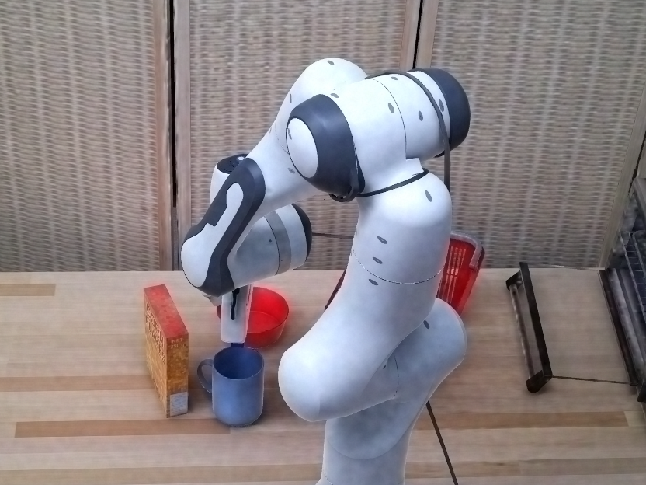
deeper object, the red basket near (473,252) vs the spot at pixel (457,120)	red basket near (473,252)
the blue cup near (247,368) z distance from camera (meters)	2.22
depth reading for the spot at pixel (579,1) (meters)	2.33
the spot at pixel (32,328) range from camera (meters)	2.36
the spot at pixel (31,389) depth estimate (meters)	2.24
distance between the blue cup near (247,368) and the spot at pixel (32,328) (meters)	0.39
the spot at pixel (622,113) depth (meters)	2.46
